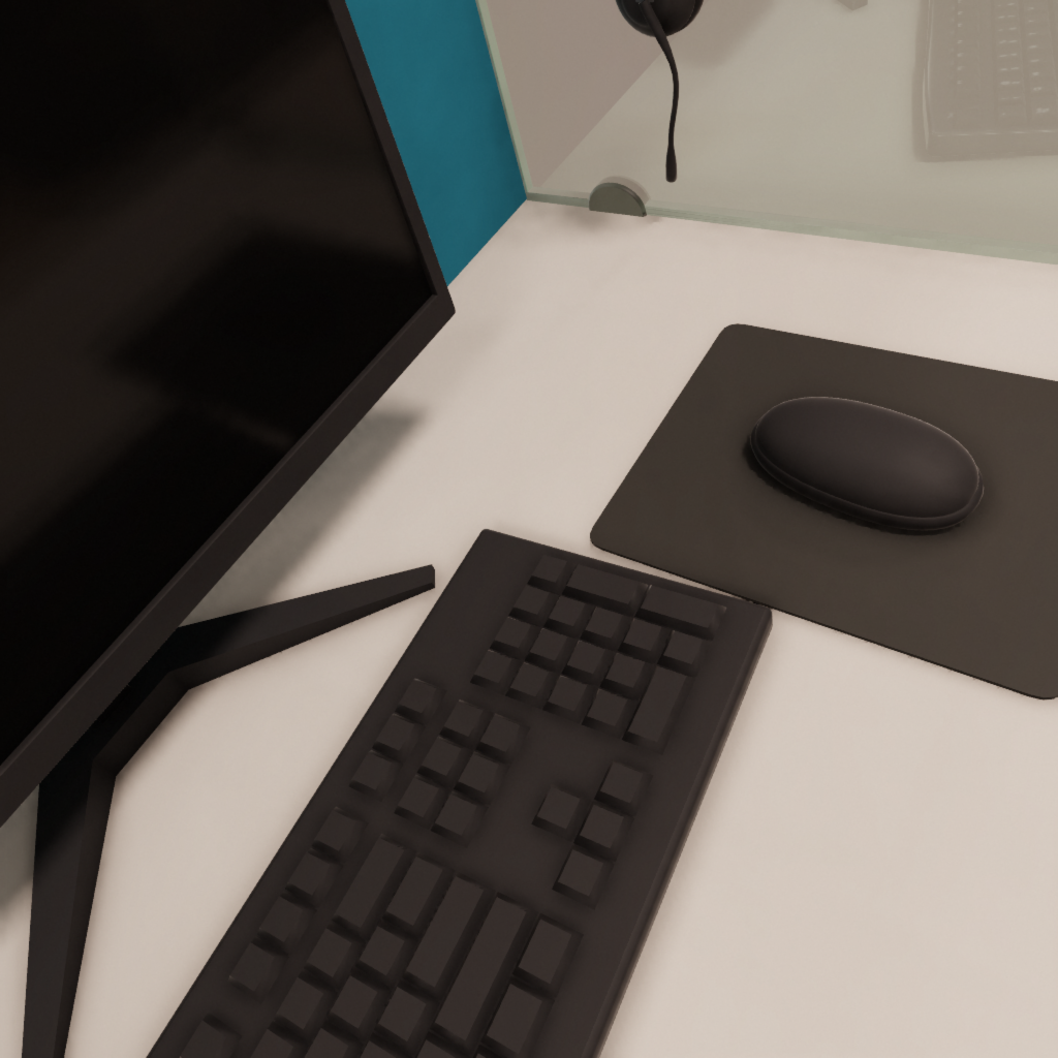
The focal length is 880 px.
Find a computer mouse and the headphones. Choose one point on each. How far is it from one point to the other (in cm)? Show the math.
Computer mouse: pixel (875, 486), depth ≈ 40.2 cm
Headphones: pixel (661, 22), depth ≈ 48.8 cm
Offset in the image plane ≈ 27.6 cm
Depth offset = 48.8 - 40.2 = 8.6 cm
Straight-line distance = sqrt(offset in the image plane^2 + depth offset^2) = sqrt(27.6^2 + 8.6^2) = 28.9 cm
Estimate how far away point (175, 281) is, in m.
0.324
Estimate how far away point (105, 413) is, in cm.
31.7
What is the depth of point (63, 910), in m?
0.379
